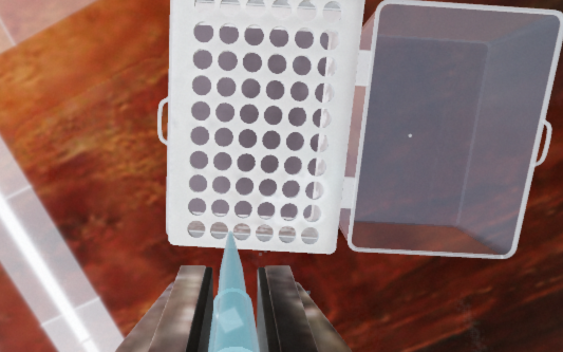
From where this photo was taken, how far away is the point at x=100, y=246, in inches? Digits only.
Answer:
7.7
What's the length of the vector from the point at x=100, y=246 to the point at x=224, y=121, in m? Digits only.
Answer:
0.114
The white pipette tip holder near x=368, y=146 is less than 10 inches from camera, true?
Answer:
yep
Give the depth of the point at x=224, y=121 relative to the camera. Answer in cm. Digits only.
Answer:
19.3
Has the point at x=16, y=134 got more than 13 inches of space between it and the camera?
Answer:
nope
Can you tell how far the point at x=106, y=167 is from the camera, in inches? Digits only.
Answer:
7.5
